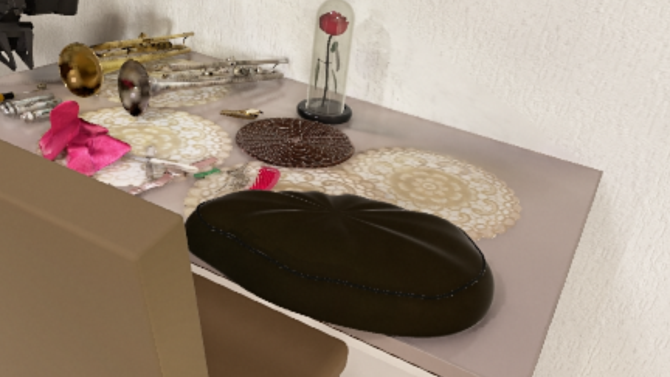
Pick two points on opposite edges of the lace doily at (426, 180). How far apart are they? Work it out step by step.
True size ≈ 35.4 cm
Opposite edges: (359, 150), (514, 220)
Size in the image = sqrt((514 - 359)^2 + (220 - 150)^2) = 170 px
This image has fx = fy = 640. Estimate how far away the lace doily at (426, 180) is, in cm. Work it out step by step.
Depth = focal length * true size / size in the image = 640 * 35.4 / 170 = 133.3 cm
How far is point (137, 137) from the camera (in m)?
1.27
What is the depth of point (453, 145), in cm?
143.9
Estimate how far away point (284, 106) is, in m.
1.53
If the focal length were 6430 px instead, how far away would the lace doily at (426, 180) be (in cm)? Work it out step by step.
Depth = focal length * true size / size in the image = 6430 * 35.4 / 170 = 1339.0 cm
